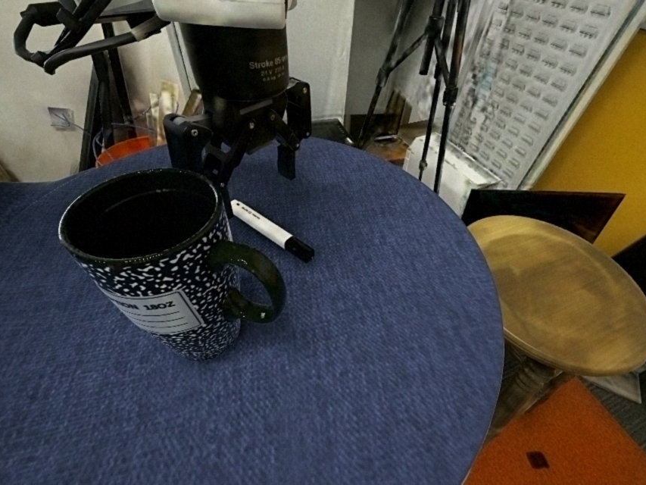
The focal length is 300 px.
The white marker near (271, 234): how much farther than the black speckled mug near (120, 220)?
15.6 centimeters

the depth at pixel (617, 451)?
85.7 centimeters

From the camera, how far is pixel (644, 450)?
86.0 centimeters

What's the range from the camera to pixel (357, 106)?
201.6 centimeters

Under 200 centimeters from the camera, pixel (641, 220)?
yes

